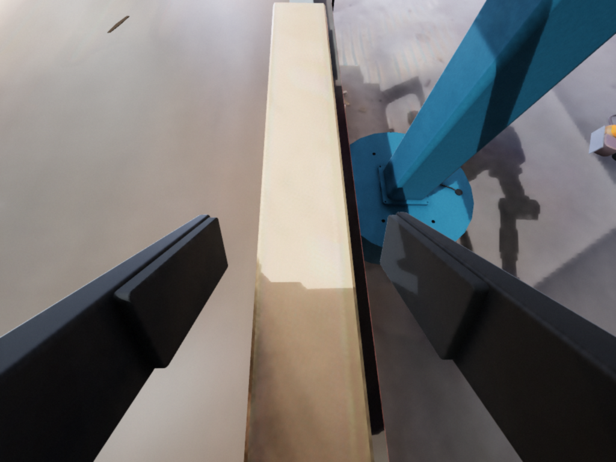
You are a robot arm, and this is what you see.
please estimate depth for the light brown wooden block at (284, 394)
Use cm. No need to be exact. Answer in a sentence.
Its depth is about 5 cm.
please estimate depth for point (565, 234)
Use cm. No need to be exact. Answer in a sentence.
Its depth is about 102 cm.
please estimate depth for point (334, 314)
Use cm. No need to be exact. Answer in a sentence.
Its depth is about 6 cm.
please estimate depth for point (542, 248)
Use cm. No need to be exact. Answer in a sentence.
Its depth is about 99 cm.
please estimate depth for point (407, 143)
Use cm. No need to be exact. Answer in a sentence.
Its depth is about 59 cm.
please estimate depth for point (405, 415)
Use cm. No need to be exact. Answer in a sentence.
Its depth is about 75 cm.
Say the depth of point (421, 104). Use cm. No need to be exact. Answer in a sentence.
The camera is 134 cm from point (421, 104).
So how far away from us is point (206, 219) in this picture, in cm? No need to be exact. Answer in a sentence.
Point (206, 219) sits about 7 cm away.
